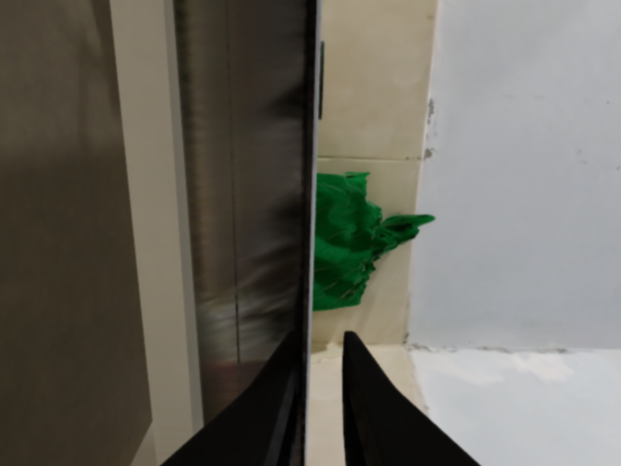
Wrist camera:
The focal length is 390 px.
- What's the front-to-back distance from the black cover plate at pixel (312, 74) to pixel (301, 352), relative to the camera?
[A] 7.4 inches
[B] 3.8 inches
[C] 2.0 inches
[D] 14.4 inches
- [B]
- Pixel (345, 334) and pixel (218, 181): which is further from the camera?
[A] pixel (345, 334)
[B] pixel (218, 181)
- [B]
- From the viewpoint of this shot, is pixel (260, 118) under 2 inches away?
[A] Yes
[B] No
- [B]
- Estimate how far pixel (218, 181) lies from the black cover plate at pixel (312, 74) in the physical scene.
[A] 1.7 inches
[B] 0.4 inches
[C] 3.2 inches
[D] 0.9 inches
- [C]
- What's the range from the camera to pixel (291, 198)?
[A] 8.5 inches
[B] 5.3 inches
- [B]
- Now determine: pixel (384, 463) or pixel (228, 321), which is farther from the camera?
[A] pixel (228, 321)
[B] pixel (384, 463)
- [A]
